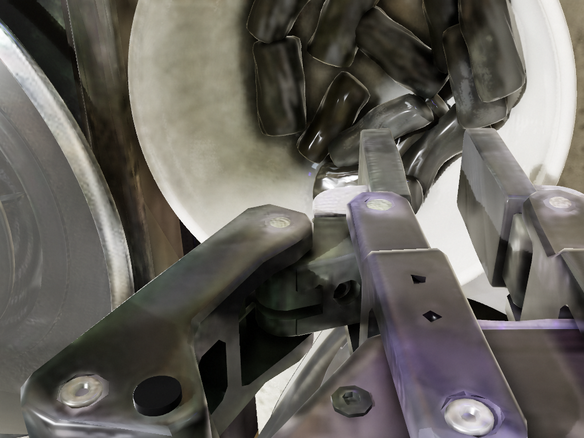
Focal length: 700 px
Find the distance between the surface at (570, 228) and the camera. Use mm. Approx. 120 millimeters.
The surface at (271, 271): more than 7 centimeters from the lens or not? Yes.
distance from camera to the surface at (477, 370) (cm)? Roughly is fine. Approx. 8 centimeters.
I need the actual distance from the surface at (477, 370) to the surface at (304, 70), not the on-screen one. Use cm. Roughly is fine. Approx. 25 centimeters.
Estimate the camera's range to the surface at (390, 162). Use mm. Approx. 149 millimeters.
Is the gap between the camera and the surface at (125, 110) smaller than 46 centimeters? Yes.
